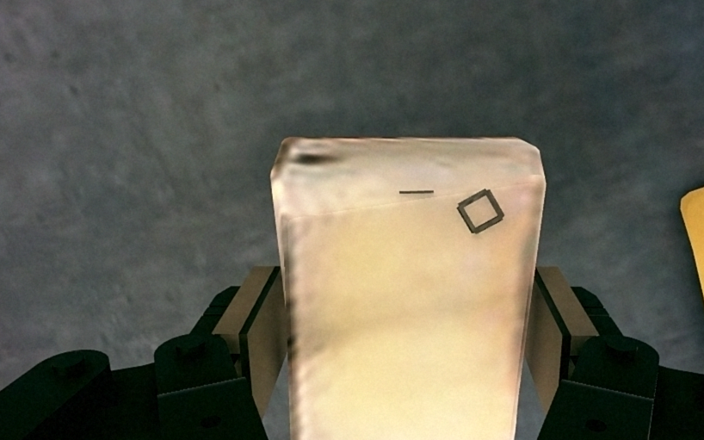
1. Who's farther from the camera here, pixel (694,52) or the white box located at (376,312)?
Pixel (694,52).
2. Looking at this photo, would you say pixel (688,321) is nearer to the camera than pixel (241,355)? True or false?
False.
3. How far into the scene is pixel (540,7), counting from the camera (cm)?
19.8 centimetres.
4. For the log: distance between pixel (206,315) and the white box located at (376,312) (cm)?
3.6 centimetres.
5. How far is pixel (32,7) from where the picture was taken (cm)?
21.1 centimetres.
6. What's the distance to pixel (206,315) from the camera position (cm)?
13.6 centimetres.
7. depth of pixel (608,76)
(Unit: cm)
20.2 centimetres.
